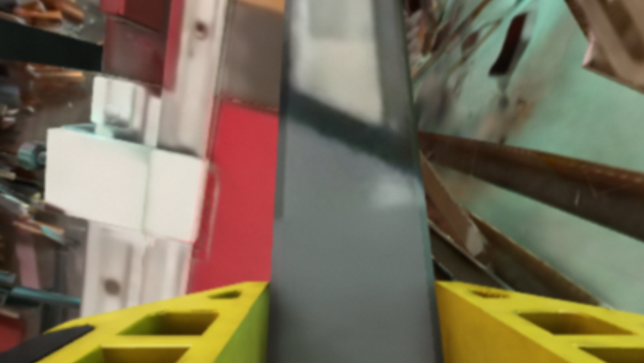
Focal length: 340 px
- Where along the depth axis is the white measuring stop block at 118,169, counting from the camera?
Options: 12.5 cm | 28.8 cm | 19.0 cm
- 19.0 cm
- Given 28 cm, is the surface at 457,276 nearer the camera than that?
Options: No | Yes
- No
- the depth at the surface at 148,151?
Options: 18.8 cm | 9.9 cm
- 18.8 cm
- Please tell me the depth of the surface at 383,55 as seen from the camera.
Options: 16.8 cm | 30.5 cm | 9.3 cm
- 9.3 cm
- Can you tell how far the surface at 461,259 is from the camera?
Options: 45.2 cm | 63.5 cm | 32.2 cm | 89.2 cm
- 45.2 cm
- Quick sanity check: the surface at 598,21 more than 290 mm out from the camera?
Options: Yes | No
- No
